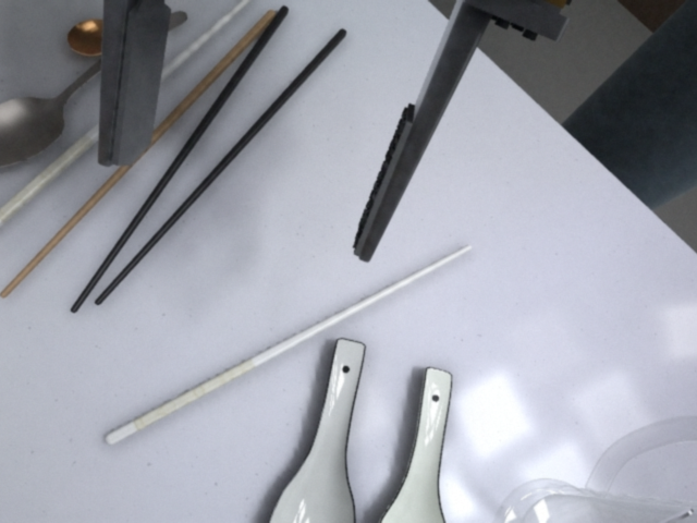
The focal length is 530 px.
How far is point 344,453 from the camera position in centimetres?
27.2

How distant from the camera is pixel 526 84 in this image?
4.698ft

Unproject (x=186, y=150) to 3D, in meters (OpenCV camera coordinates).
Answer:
(-0.094, -0.065, 0.316)

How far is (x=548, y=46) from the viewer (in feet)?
4.88

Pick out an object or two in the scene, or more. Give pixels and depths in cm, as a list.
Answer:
- black chopstick (167,179): 30.9 cm
- white ceramic spoon (327,469): 27.5 cm
- white chopstick (310,330): 29.5 cm
- metal spoon (12,126): 30.3 cm

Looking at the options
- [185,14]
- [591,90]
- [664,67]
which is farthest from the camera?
[591,90]

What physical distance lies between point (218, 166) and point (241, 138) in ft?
0.07

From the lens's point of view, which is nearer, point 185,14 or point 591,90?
point 185,14

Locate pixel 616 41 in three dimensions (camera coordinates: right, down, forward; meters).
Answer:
(0.802, -0.655, 1.541)

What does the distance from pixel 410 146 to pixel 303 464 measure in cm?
17.9

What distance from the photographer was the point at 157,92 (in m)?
0.19

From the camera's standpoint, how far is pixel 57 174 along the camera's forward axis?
0.30m

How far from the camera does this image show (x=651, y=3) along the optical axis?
152.7cm

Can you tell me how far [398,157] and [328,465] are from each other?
0.18 meters

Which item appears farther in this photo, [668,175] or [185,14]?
[668,175]

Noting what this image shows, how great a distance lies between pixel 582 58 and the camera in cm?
149.7

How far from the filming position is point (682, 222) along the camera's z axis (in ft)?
4.54

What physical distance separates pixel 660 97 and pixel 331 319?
1.496 ft
